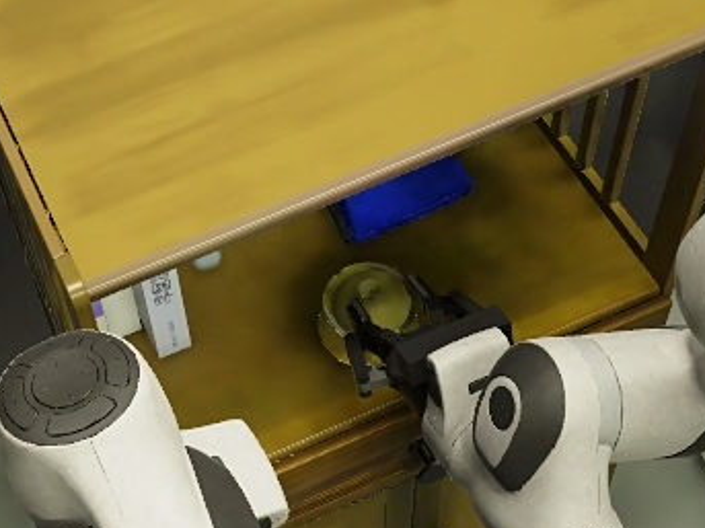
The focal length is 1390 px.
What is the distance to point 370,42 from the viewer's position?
3.576 ft

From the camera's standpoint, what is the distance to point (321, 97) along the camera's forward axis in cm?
105.9

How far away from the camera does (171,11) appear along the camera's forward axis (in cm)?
111.2

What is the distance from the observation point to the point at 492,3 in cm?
111.1

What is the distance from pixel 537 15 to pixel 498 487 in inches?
14.37

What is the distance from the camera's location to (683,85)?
2.305m

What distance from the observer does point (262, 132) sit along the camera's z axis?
104.1 cm

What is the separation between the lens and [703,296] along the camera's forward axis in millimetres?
828

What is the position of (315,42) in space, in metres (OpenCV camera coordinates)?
(-0.029, -0.174, 1.091)

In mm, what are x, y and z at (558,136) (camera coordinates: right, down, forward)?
(213, -133, 1485)

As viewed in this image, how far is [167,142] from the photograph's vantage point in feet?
3.400

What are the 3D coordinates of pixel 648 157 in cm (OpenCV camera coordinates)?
(47.1, -17.2, 229.7)

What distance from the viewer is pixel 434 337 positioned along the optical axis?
112.2 cm
